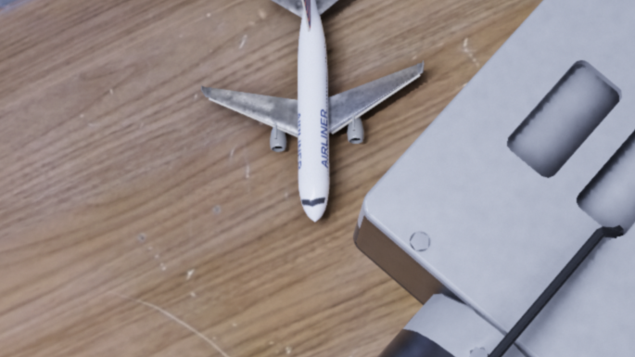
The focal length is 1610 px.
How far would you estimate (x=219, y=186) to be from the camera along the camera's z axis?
908 mm

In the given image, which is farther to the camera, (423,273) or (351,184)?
(351,184)

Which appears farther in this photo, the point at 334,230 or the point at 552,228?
the point at 334,230

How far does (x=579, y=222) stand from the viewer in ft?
1.413

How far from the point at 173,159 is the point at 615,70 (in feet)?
1.659

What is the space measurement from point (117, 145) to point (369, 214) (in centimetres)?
52.2

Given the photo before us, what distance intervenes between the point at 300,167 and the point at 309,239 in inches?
1.58

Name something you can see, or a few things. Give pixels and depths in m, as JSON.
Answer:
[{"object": "toy airplane", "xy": [331, 116], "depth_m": 0.896}]

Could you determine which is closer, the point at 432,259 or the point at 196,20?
the point at 432,259

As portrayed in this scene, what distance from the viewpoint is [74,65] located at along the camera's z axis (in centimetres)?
96.1

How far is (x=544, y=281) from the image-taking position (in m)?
0.426

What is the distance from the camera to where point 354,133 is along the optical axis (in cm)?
88.9

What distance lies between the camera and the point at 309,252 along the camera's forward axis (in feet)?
2.886

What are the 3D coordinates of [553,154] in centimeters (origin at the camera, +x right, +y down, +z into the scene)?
(6.5, -0.7, 44.5)

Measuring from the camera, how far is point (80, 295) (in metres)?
0.900

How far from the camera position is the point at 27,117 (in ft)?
3.131

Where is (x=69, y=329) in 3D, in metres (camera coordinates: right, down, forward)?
(-0.138, 0.084, 0.893)

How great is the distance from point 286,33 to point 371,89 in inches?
2.85
